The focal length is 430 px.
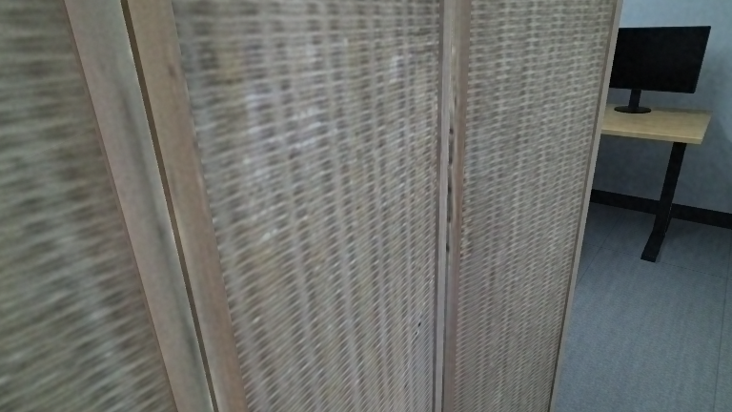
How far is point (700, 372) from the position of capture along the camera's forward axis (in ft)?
5.550

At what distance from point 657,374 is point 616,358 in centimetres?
14.4

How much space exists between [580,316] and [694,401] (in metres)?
0.536

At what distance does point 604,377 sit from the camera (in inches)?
66.62

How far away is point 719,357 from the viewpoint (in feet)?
5.773

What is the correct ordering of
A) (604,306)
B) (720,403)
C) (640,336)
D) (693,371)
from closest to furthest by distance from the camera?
(720,403) → (693,371) → (640,336) → (604,306)

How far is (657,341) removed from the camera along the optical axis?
6.089 feet

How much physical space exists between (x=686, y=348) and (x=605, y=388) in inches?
18.73

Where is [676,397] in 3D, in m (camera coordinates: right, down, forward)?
(1.140, 0.702, 1.590)

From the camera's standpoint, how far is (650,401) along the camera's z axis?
5.172ft

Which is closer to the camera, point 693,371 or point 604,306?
point 693,371

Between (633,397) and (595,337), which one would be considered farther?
(595,337)

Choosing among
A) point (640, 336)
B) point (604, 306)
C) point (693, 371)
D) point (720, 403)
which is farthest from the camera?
point (604, 306)

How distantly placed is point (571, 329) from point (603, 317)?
0.199 m

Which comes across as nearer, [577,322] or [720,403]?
[720,403]

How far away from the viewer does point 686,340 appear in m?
1.853

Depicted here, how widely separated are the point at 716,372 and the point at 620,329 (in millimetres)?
349

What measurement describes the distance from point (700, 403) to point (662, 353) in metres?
0.257

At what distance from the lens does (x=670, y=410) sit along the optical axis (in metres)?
1.539

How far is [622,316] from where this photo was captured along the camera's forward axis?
2021mm

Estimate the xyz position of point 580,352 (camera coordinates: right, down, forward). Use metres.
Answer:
(0.904, 0.616, 1.820)

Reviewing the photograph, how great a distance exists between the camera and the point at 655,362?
5.733 feet

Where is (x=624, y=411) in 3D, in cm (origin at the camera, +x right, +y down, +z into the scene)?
(92.4, 73.3, 154.5)
